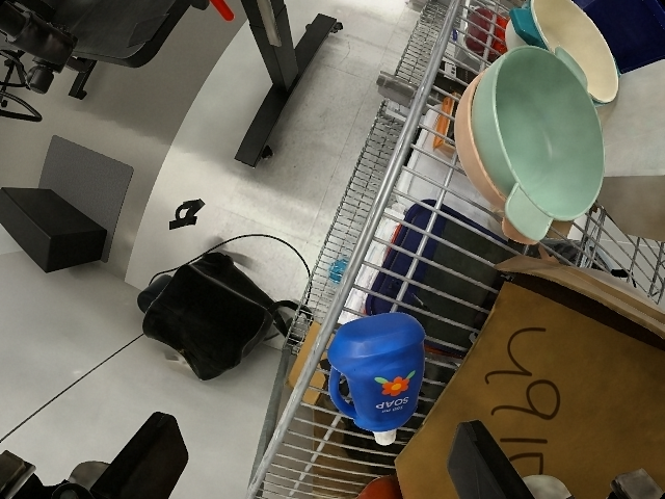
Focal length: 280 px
| tool-frame up/down offset to the green bowl near <539, 182> (meters; use signs: + is down) | -0.101 |
| alignment offset from the gripper's centerline to the peach bowl near <489, 193> (meters; positive means right and down) | [+0.111, -0.086] |
| forward TCP travel left to the peach bowl near <489, 193> (meters) | 0.096 |
| Tool tip up/down in camera frame to the point at <101, 42> | up |
| the point at <566, 191> vertical misalignment, end effector frame (meters; positive means down) | -0.094 |
| the green bowl near <539, 182> along-axis offset from fingertips (meters) | 0.113 |
| gripper advance to level with the blue soap bottle (meters) | 0.093 |
| the green bowl near <539, 182> lateral offset from jaws (meters; use signs: + is right) | +0.173 |
